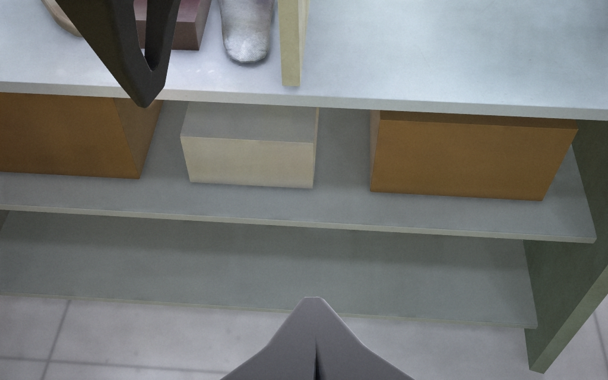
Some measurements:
Input: How distant is the spot at pixel (36, 113) from the spot at pixel (250, 170)? Report lengths in centimetres. Digits only.
Output: 35.5
Input: Checking: how far is the spot at pixel (474, 139) from my camera right now? Report lengths in centimetres. Digits only.
Output: 95.2
Input: is the spot at pixel (33, 173) nearer to camera compared to the spot at pixel (287, 330)
Write 1 for yes and 0 for no.
Output: 0
Input: For this image, determine the depth of the spot at pixel (36, 113). Report lengths in centimetres. Digits only.
Output: 97.4
Input: What's the distance to the spot at pixel (250, 170) from the camera position? Report lengths in centimetres. Digits only.
Output: 104.8
